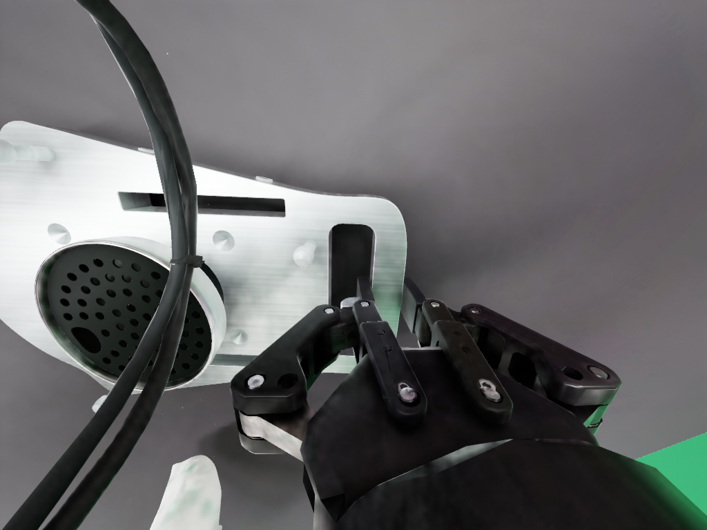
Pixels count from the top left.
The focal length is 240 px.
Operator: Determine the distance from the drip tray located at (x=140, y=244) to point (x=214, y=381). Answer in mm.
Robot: 122 millimeters
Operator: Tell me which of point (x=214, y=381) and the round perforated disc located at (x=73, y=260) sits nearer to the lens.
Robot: the round perforated disc located at (x=73, y=260)
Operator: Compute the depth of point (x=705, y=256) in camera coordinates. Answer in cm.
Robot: 21 centimeters
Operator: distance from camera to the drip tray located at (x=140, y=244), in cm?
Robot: 11 centimeters
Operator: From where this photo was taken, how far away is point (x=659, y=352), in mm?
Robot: 246 millimeters
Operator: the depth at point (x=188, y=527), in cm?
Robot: 16 centimeters
